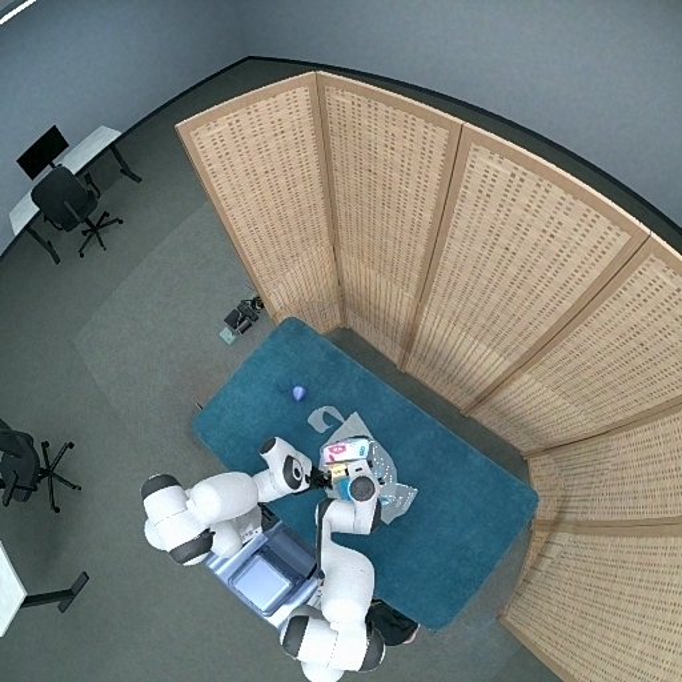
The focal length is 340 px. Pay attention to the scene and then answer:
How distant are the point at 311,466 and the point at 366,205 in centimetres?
91.7

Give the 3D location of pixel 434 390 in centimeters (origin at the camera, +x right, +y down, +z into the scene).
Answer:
(58.1, 30.9, 206.4)

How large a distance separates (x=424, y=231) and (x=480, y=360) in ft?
2.164

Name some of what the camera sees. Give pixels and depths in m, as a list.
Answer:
- clear plastic bag [398,504]: 1.097 m

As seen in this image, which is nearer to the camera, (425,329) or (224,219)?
(224,219)

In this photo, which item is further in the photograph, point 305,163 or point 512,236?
point 305,163

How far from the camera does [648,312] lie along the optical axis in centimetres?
61.1

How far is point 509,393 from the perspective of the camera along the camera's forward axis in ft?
4.725

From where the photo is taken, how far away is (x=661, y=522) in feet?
2.283

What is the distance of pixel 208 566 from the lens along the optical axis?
143.1 centimetres

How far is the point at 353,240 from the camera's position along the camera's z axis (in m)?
1.417

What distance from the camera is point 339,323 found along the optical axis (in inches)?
89.86

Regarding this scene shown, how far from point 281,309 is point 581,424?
1.548 metres

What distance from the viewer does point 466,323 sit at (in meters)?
1.259

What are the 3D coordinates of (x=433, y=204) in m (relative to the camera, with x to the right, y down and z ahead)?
(0.265, -0.391, 0.910)

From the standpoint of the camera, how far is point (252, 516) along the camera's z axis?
114.7 centimetres

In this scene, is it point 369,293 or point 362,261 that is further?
point 369,293

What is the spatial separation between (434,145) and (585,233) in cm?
41.9
